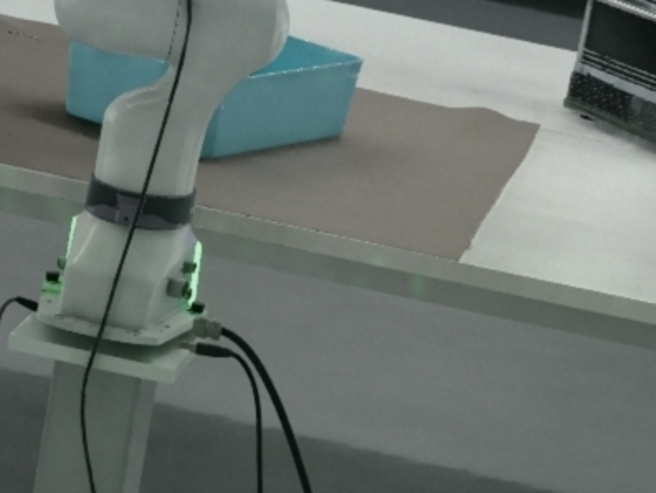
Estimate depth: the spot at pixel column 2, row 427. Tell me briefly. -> Roughly 5.63 m from the viewpoint.
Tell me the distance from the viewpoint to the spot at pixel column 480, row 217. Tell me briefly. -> Roughly 4.32 m from the viewpoint.
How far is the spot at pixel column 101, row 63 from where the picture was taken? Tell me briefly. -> The camera is 4.41 m from the spot at pixel column 101, row 63.
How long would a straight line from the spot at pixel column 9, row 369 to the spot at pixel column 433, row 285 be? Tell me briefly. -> About 1.89 m apart.
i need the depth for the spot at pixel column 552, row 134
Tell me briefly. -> Roughly 4.85 m from the viewpoint.
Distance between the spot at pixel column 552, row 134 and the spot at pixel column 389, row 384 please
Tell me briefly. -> I'd say 1.45 m.
